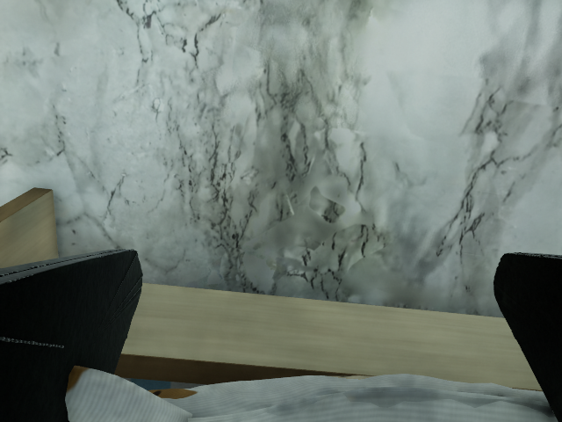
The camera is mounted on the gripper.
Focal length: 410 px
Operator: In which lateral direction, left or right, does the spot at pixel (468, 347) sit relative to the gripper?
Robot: right
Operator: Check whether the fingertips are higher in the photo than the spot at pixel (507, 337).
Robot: yes
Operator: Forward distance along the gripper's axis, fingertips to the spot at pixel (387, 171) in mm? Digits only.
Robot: 146
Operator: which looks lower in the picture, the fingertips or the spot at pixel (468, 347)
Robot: the spot at pixel (468, 347)
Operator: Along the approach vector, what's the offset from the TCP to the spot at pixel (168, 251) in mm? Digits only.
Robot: 126
